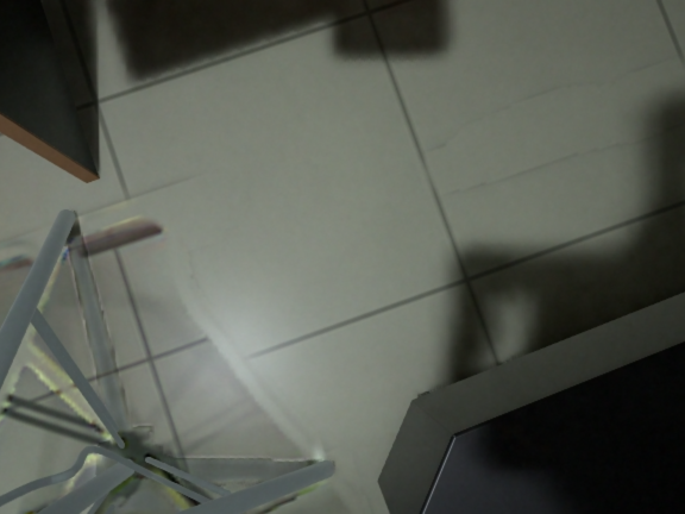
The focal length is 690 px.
excess range of the spot at [408, 456] relative to the spot at [451, 482]	11.3 cm
depth reading for the spot at [667, 464]	49.5 cm
the spot at [645, 420] distance from viewpoint	49.7 cm
the spot at [533, 508] distance from lens	48.8 cm
nearest to cam (the spot at [548, 430]|the spot at [69, 91])	the spot at [548, 430]
estimated 3D distance, the spot at [408, 456] to the spot at [69, 91]	52.6 cm
